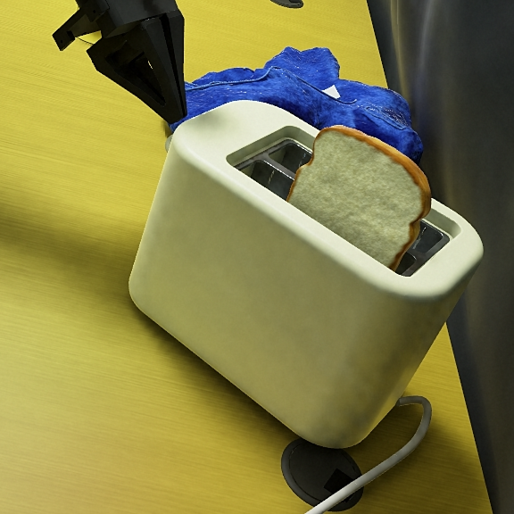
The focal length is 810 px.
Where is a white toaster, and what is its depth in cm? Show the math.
Position in the image: (357, 351)
Edge pixels: (156, 191), (426, 353)
Span in the image = √((426 - 156)² + (353 - 191)²) = 315 px
True span ≈ 21.8 cm
Depth = focal length · true span / span in the image = 810 · 21.8 / 315 = 56.1 cm
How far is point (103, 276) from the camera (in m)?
0.692
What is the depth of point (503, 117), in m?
0.644
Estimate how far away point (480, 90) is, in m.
0.682
